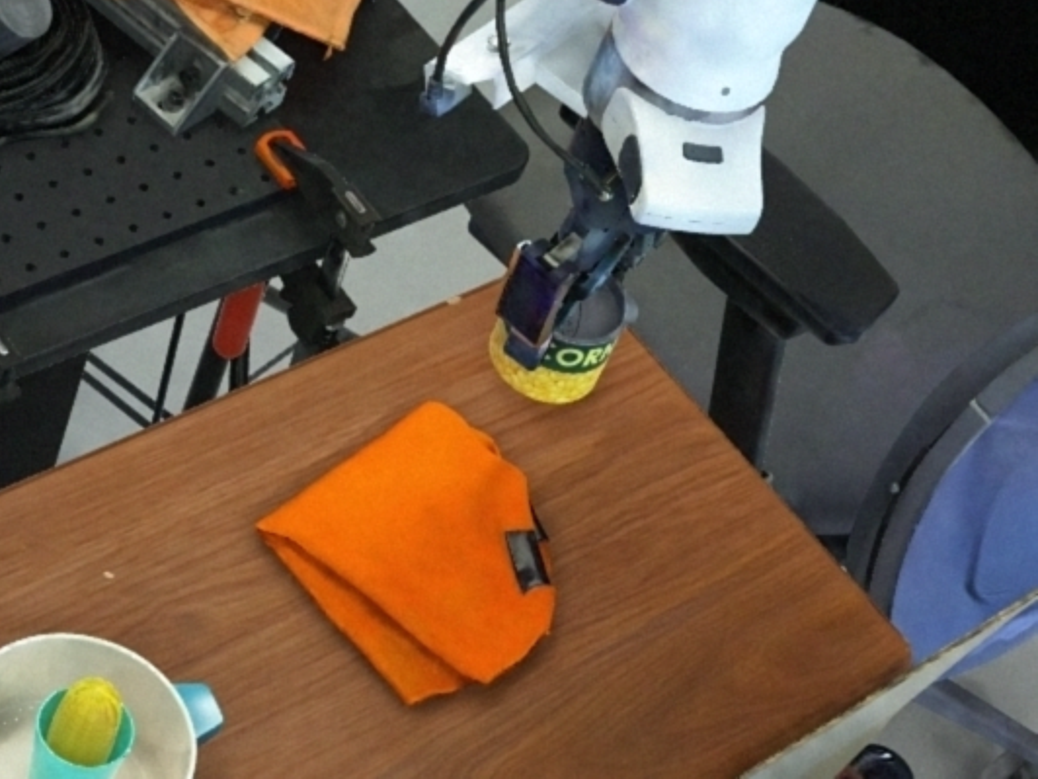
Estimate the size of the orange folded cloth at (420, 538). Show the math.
Physical size ≈ 15.6 cm
Opposite edges: (352, 457), (520, 659)
Size in the image = √((520 - 352)² + (659 - 457)²) = 263 px
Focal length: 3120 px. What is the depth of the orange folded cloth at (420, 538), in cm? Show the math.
Depth = focal length · physical size / size in the image = 3120 · 15.6 / 263 = 185.1 cm
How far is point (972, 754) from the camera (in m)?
2.78
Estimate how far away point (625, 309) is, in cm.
170.7
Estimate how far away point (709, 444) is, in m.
1.90
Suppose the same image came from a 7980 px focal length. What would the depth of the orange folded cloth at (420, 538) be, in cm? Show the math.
Depth = focal length · physical size / size in the image = 7980 · 15.6 / 263 = 473.3 cm
